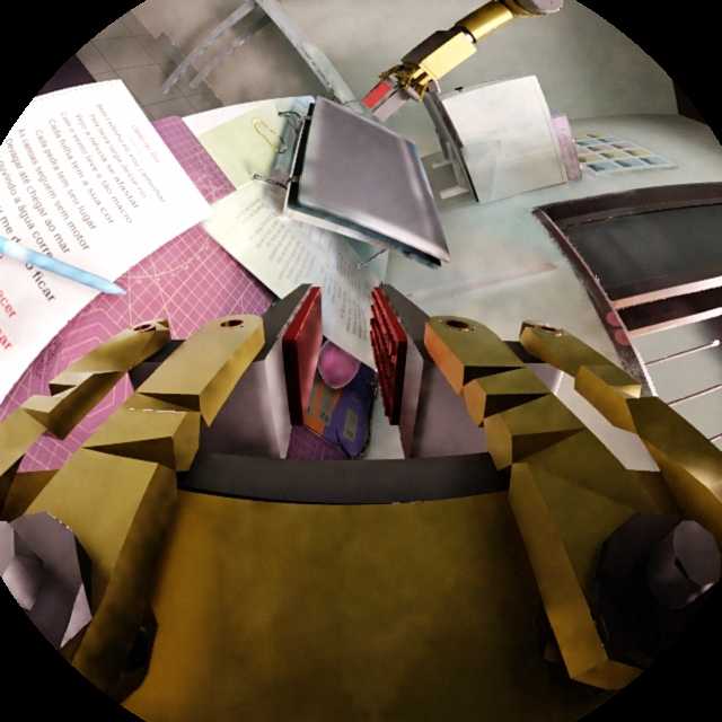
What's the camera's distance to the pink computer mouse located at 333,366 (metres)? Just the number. 0.324
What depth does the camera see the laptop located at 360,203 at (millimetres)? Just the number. 337
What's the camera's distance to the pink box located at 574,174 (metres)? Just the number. 0.507
